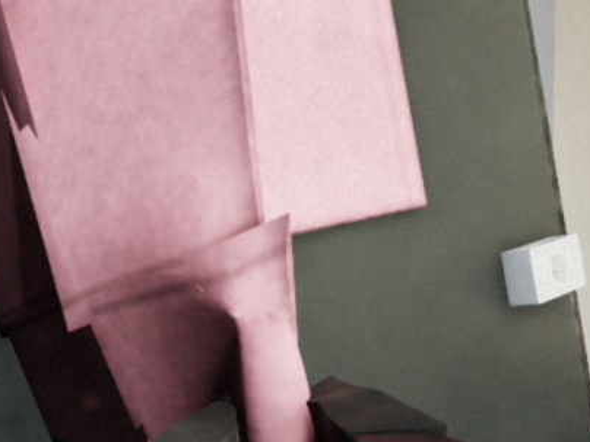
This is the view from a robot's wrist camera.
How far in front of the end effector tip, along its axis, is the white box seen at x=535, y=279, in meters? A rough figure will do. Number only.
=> 0.30
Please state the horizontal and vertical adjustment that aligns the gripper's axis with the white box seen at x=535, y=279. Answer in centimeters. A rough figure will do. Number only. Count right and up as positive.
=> [19, -14]
